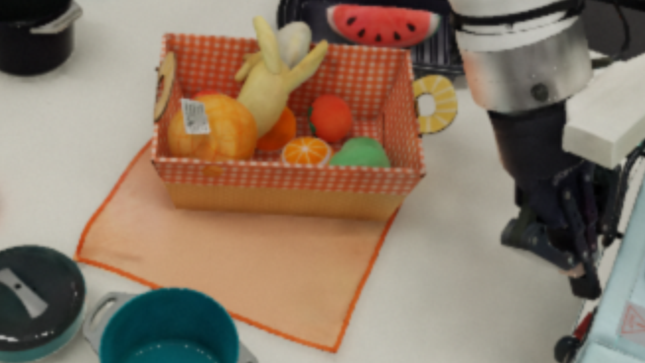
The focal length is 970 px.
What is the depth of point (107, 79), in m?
1.118
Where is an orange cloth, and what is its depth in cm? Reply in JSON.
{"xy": [154, 245], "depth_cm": 95.8}
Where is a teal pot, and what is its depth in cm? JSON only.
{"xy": [144, 348], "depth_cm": 87.5}
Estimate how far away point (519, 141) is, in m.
0.686
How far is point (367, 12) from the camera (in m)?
1.163
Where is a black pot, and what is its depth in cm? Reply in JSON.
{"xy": [34, 32], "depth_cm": 105.3}
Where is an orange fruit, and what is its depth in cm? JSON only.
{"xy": [212, 141], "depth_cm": 90.5}
